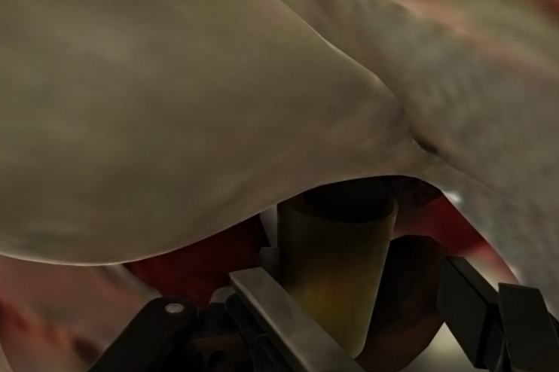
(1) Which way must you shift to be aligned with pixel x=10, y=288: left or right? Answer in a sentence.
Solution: I'm going with left.
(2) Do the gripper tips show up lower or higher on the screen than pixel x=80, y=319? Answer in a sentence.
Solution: In the picture, the gripper tips appear higher than pixel x=80, y=319.
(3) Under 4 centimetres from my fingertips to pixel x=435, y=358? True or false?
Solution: False.
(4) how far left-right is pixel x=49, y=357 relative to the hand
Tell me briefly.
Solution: Roughly 17.9 centimetres left for pixel x=49, y=357.
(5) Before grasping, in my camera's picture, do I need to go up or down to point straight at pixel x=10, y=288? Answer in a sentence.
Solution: Go down to aim at pixel x=10, y=288.
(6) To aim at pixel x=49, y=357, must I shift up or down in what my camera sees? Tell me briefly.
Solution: Down.
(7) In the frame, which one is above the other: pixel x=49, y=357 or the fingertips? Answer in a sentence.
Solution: In the frame, the fingertips are above pixel x=49, y=357.
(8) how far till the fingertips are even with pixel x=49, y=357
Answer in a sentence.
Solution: I'd say 8.8 centimetres.
